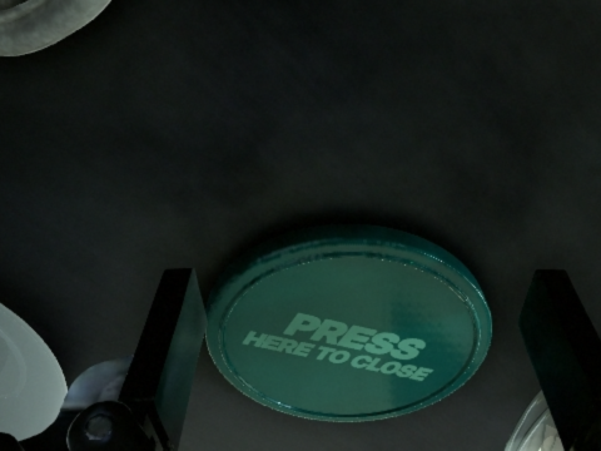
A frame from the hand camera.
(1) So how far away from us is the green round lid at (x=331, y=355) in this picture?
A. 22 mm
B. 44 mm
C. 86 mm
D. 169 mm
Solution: D
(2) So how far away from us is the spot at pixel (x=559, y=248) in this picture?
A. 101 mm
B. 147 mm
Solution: B
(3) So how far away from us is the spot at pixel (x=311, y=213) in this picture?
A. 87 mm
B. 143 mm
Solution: B
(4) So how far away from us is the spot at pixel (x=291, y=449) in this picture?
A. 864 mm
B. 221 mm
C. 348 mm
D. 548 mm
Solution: B
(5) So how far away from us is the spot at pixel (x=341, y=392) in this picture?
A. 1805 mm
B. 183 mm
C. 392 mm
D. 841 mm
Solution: B
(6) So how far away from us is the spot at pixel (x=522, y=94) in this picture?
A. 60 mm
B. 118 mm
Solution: B
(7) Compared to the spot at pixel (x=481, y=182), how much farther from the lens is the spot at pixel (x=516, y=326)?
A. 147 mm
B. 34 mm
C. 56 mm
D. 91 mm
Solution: B
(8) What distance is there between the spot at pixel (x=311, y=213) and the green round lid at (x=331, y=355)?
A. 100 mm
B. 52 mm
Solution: B
